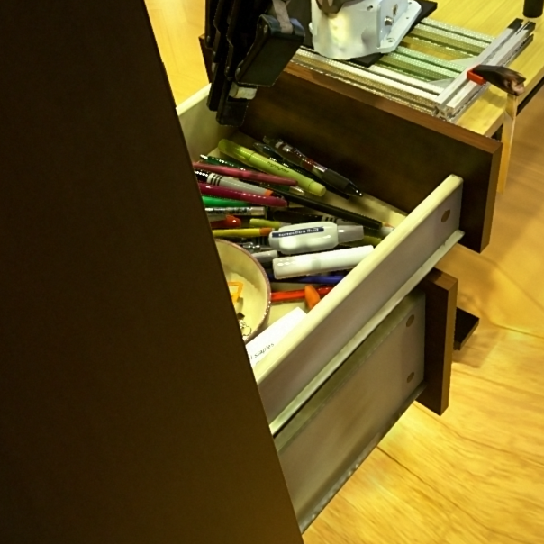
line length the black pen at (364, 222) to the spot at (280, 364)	20.3 cm
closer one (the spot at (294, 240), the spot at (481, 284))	the spot at (294, 240)
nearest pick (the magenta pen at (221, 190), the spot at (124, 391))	the spot at (124, 391)
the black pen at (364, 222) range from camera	64.8 cm
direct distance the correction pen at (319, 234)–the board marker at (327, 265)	3.7 cm
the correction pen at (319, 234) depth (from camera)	63.4 cm
